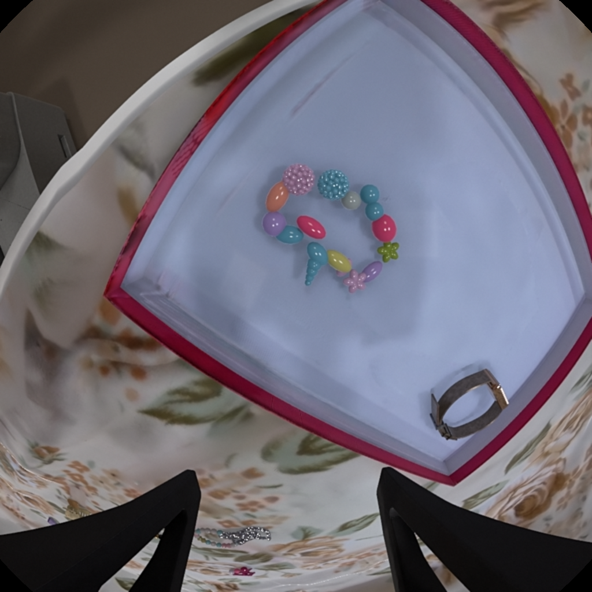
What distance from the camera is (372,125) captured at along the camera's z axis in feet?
0.35

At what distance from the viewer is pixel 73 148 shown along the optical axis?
434mm

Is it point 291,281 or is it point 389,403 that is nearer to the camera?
point 291,281

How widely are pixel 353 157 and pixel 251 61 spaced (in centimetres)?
6.3

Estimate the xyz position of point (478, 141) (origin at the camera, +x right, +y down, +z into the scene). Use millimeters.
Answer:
(101, -85, 110)

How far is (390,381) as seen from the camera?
15.5 cm

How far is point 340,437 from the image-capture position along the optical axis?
0.458 feet

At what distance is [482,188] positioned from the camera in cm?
11.9

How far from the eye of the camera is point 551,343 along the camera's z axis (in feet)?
0.52

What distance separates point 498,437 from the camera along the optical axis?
0.17 m

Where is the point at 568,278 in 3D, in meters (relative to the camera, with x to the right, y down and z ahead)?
(0.220, -0.014, 0.141)

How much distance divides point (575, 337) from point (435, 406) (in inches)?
6.18

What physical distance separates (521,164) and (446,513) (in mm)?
182

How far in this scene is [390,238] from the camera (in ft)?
0.38

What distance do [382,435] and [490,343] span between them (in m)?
0.10

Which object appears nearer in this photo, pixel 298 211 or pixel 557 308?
pixel 298 211
